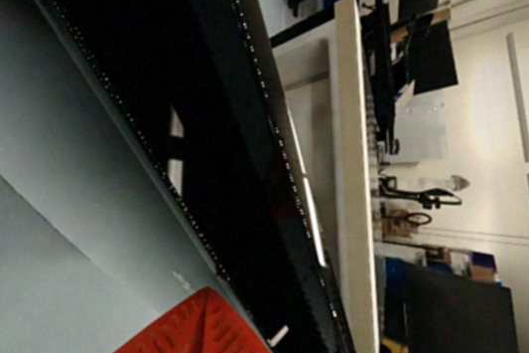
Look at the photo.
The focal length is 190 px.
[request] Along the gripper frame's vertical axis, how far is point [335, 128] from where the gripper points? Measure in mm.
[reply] 115 up
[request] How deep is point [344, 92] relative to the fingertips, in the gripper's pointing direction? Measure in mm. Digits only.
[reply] 141
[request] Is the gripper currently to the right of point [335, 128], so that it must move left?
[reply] no
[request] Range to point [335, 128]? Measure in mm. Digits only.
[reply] 223
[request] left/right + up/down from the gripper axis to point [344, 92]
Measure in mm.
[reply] 132 right and 155 up
